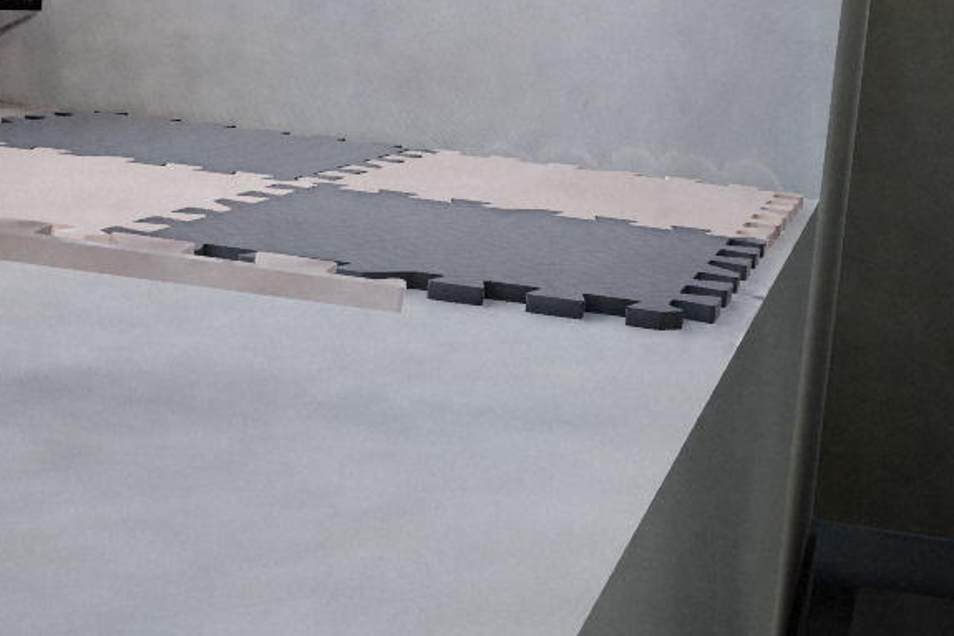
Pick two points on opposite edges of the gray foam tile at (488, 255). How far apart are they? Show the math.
True size ~ 28.3 cm
Opposite edges: (197, 219), (739, 287)
Size in pixels = sqrt((739 - 197)**2 + (287 - 219)**2) = 546 px
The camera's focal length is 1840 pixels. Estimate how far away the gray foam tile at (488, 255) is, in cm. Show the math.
Depth = focal length * true size / size in pixels = 1840 * 28.3 / 546 = 95.4 cm
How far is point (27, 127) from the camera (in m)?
1.316
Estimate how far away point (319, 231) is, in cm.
95.7
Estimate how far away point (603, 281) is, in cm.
88.7
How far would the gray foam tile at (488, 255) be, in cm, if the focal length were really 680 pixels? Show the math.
Depth = focal length * true size / size in pixels = 680 * 28.3 / 546 = 35.2 cm
